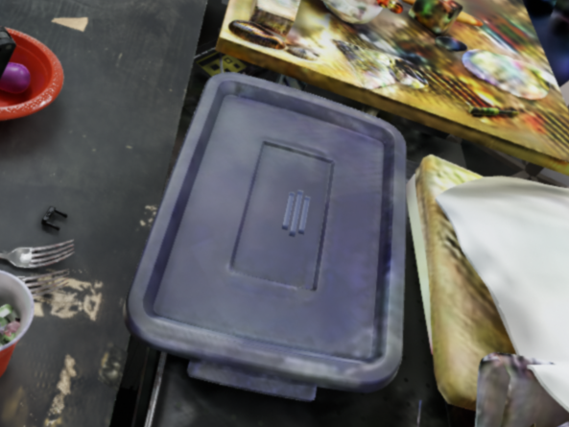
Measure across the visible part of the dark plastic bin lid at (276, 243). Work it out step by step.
True size: about 26.1 cm
Edges: (158, 206), (404, 283)
Size in the image = sqrt((404 - 158)^2 + (283 - 206)^2) = 258 px
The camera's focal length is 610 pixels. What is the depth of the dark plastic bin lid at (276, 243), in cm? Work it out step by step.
Depth = focal length * true size / size in the image = 610 * 26.1 / 258 = 61.7 cm
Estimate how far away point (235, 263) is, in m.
0.618
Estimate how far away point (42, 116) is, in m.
0.804
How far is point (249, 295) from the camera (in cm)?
59.5
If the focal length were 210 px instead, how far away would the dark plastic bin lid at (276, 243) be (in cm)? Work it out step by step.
Depth = focal length * true size / size in the image = 210 * 26.1 / 258 = 21.2 cm
